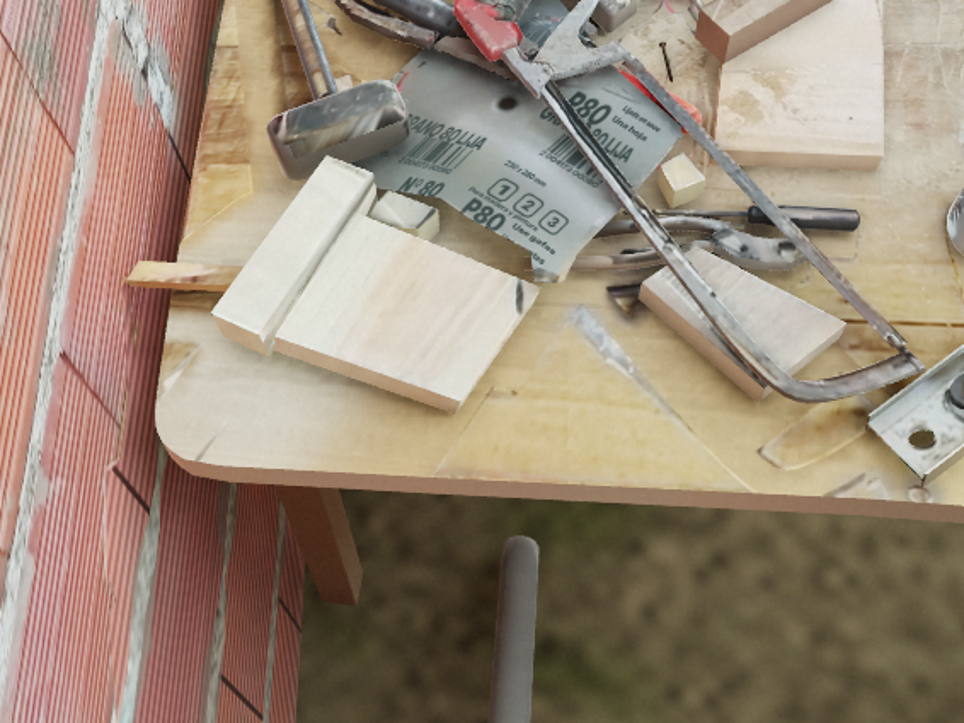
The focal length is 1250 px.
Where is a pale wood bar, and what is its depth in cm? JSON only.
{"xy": [249, 294], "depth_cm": 91.2}
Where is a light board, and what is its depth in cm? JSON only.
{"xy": [760, 94], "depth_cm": 98.3}
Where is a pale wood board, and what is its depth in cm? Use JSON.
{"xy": [382, 324], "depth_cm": 90.7}
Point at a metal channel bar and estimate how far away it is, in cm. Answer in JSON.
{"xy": [944, 408], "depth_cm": 84.8}
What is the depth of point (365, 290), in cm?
91.5
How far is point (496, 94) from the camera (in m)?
1.01
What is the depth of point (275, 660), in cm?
147.1
